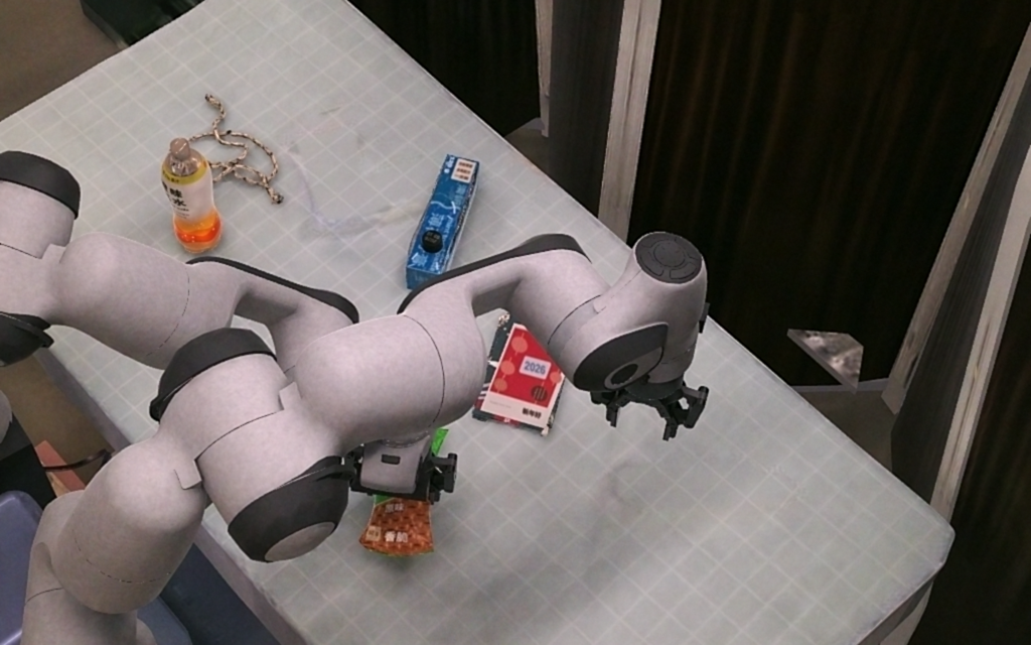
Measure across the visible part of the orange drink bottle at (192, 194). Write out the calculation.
Actual size: about 6.0 cm
Edges: (169, 200), (212, 189)
Apparent size = sqrt((212 - 169)^2 + (200 - 189)^2) = 44 px
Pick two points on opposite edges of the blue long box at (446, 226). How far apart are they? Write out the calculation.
Actual size: about 6.0 cm
Edges: (421, 217), (461, 231)
Apparent size = sqrt((461 - 421)^2 + (231 - 217)^2) = 42 px
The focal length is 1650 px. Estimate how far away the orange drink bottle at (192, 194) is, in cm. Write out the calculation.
Distance = focal length * actual size / apparent size = 1650 * 6.0 / 44 = 225.0 cm
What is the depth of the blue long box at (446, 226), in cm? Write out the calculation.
Distance = focal length * actual size / apparent size = 1650 * 6.0 / 42 = 235.7 cm
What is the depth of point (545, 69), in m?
3.185
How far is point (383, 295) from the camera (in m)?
2.297
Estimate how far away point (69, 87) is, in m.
2.502
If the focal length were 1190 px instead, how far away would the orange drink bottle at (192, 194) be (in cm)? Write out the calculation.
Distance = focal length * actual size / apparent size = 1190 * 6.0 / 44 = 162.3 cm
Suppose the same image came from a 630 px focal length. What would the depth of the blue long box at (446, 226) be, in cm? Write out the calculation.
Distance = focal length * actual size / apparent size = 630 * 6.0 / 42 = 90.0 cm
